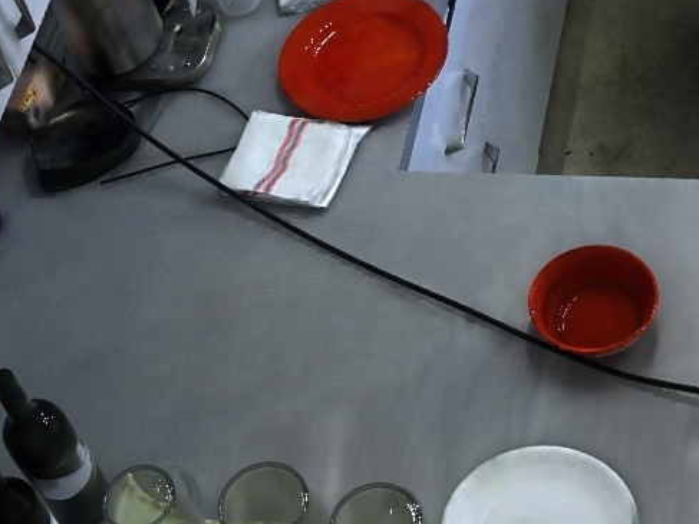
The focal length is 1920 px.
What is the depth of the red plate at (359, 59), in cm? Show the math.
Physical size ~ 25.6 cm
Edges: (281, 83), (446, 28)
Size in pixels = sqrt((446 - 281)**2 + (83 - 28)**2) = 174 px
Depth = focal length * physical size / size in pixels = 1920 * 25.6 / 174 = 282.5 cm
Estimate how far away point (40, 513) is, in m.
2.324
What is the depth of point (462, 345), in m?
2.488
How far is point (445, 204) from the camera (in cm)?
264.6
